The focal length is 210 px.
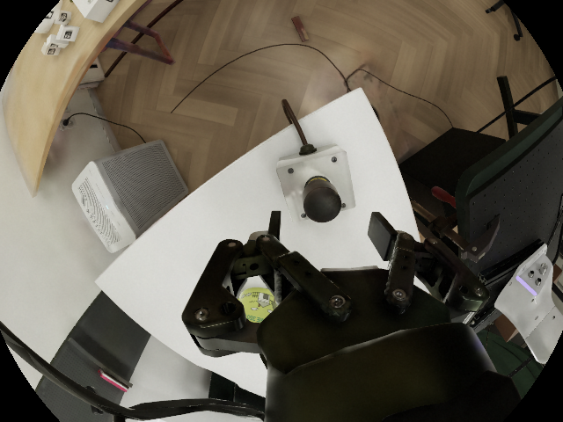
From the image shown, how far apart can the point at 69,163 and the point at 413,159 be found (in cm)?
169.9

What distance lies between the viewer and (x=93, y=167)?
1.707 feet

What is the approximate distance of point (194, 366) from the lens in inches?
33.89

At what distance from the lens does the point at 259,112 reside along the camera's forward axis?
0.902 meters

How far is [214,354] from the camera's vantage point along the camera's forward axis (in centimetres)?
7.2

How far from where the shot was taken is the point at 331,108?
24.5cm

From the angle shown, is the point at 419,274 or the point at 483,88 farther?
the point at 483,88

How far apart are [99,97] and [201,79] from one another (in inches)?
29.80

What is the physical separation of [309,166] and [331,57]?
87.5cm

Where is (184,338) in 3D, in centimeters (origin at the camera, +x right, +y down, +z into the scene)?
(-29.1, 38.3, 50.4)

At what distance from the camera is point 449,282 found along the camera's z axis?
0.090 meters

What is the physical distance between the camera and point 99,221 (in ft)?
2.015

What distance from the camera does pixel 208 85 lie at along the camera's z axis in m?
0.845

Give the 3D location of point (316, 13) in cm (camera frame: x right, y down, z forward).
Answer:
(16.2, -92.3, 66.8)

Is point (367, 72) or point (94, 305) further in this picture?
point (367, 72)

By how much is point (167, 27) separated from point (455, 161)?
152.8cm

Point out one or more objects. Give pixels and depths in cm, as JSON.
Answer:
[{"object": "air cleaner", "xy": [127, 203], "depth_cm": 63.2}, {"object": "stop button", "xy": [313, 185], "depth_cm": 19.7}]

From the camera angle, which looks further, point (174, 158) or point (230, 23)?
point (174, 158)
